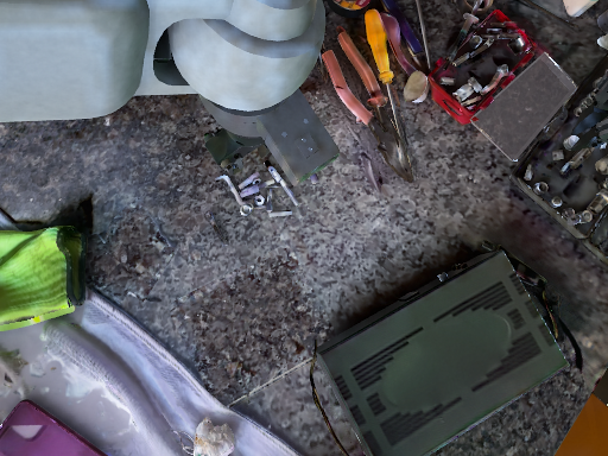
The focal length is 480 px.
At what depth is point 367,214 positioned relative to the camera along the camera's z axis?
2.121 ft

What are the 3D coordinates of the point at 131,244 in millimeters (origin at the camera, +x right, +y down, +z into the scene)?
(-217, 20, 604)

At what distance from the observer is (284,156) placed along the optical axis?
13.61 inches

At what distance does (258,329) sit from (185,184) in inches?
8.20

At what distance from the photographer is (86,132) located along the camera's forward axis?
24.41 inches

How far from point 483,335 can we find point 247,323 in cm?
28.7

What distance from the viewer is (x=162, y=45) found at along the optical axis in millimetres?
279

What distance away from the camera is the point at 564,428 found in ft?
2.071

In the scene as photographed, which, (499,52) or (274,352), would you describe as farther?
(499,52)

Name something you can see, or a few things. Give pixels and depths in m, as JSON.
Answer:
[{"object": "orange handled pliers", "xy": [392, 152], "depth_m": 0.650}, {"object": "crumpled scrap", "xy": [211, 442], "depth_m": 0.555}, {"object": "red socket case", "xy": [543, 94], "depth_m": 0.702}]

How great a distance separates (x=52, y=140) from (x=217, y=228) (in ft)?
0.782

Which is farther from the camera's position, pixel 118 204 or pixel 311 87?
pixel 311 87

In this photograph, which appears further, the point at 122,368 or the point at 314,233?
the point at 314,233

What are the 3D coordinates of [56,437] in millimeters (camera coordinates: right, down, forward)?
(-285, 242, 554)

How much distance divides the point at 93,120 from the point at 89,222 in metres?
0.134

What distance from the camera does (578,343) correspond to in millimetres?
652

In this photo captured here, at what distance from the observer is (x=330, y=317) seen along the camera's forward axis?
619mm

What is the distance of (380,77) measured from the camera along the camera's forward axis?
66.8cm
